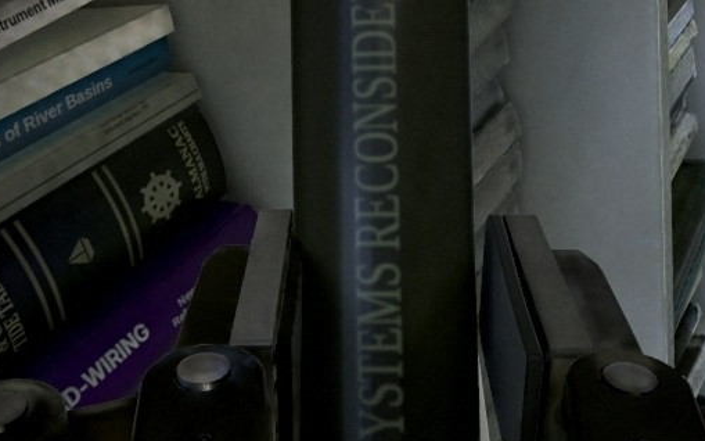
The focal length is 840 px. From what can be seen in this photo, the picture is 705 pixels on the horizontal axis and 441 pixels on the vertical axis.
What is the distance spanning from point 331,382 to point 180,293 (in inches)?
11.45

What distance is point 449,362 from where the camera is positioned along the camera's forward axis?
107mm

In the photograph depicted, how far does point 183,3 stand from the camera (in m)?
0.40

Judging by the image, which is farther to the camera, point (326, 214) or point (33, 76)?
point (33, 76)

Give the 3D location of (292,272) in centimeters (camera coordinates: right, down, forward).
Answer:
(-0.7, 0.6, 10.2)

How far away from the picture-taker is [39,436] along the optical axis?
0.07 m

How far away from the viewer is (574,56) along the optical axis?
0.66 metres

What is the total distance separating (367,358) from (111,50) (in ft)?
1.02

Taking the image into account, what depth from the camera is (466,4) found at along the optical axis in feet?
0.37

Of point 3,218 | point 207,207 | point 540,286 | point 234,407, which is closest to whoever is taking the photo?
point 234,407

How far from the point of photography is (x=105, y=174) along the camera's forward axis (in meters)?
0.37

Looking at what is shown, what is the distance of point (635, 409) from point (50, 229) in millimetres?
315

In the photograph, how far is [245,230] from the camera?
0.42 meters

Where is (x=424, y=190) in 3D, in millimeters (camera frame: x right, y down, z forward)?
(9, -4, 107)

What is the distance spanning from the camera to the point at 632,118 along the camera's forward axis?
65.3cm

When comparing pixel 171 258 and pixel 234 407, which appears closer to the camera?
pixel 234 407

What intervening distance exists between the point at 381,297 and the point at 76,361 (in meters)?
0.27
